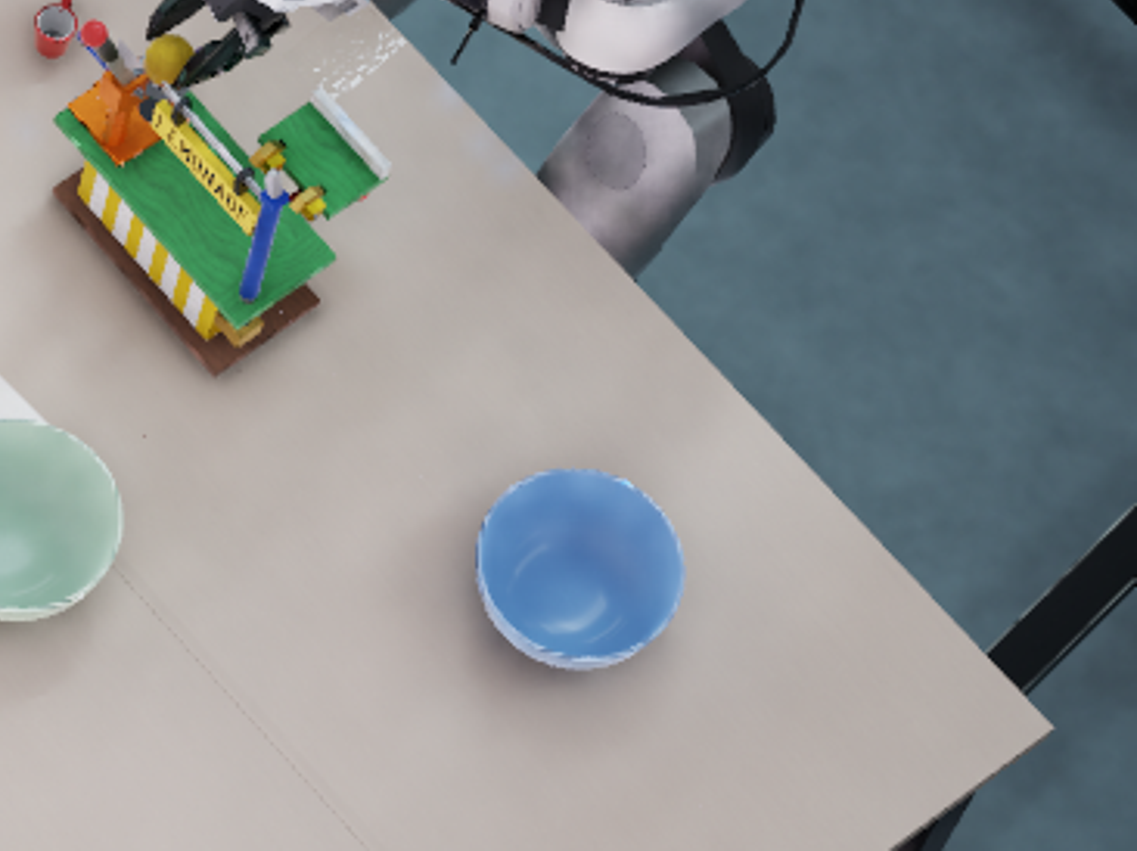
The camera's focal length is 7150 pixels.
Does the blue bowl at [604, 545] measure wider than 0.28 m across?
no
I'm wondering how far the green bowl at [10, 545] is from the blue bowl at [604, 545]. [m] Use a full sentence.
The green bowl at [10, 545] lies at a distance from the blue bowl at [604, 545] of about 0.37 m.
